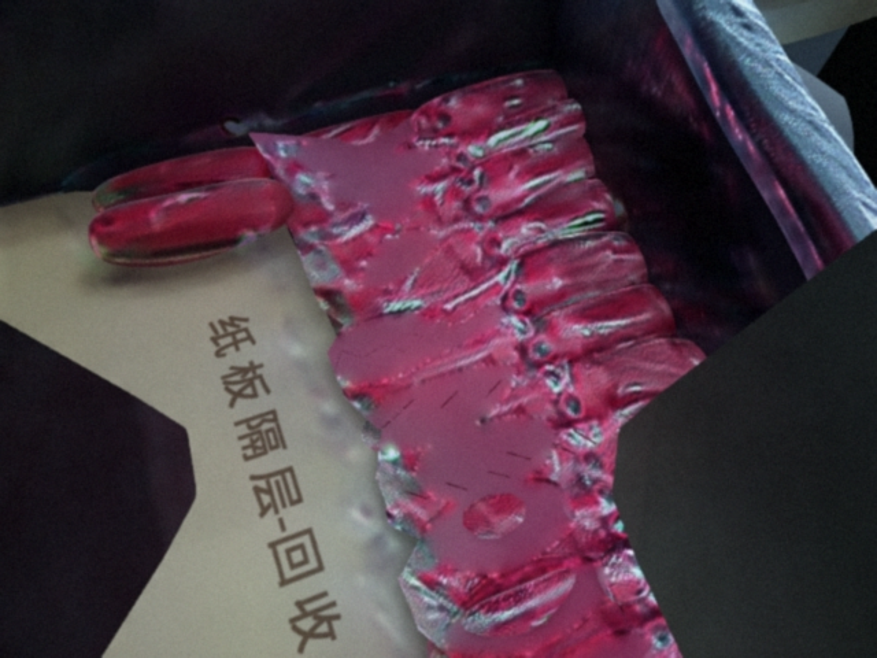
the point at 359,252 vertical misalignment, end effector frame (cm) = 6.5 down
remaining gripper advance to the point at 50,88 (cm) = 33.8
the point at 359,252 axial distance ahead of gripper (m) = 0.339
